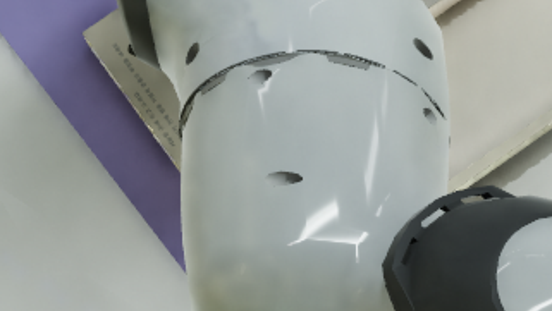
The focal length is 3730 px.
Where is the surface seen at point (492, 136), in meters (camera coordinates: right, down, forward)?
(0.115, -0.010, 1.978)

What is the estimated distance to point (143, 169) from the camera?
1.978m

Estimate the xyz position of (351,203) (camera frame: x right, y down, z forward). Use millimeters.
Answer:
(29, 19, 1448)

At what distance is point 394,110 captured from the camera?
1478mm

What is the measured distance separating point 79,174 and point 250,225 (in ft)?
1.778

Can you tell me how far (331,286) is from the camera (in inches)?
56.68

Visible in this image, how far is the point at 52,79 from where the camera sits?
6.526 ft

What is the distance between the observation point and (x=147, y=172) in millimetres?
1978

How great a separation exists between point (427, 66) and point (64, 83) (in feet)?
1.683

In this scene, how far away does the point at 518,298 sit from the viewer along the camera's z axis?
137.3 centimetres

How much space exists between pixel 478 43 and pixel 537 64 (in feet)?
0.109

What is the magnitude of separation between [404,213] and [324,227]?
3.4cm

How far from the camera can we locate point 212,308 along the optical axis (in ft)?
4.786

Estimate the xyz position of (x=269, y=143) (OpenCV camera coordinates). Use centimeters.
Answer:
(-0.3, -0.5, 146.2)

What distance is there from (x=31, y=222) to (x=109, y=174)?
0.048 m

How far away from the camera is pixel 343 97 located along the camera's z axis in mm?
1472

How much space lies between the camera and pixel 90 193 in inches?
77.87
